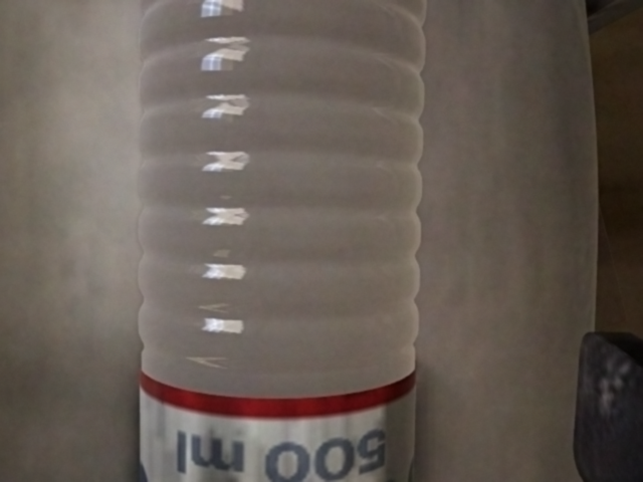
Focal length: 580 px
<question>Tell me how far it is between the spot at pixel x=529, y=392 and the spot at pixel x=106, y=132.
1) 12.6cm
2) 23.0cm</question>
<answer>1)</answer>
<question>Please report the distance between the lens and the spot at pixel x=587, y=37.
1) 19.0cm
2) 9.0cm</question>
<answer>1)</answer>
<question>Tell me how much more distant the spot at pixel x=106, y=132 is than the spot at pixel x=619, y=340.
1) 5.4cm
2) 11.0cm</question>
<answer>1)</answer>
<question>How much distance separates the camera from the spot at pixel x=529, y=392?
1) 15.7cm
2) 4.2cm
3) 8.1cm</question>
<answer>1)</answer>
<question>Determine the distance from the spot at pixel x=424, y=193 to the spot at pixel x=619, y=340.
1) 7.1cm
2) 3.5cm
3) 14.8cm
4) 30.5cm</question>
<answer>1)</answer>
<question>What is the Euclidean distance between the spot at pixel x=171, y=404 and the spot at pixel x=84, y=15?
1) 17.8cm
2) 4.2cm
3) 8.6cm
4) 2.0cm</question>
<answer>3)</answer>
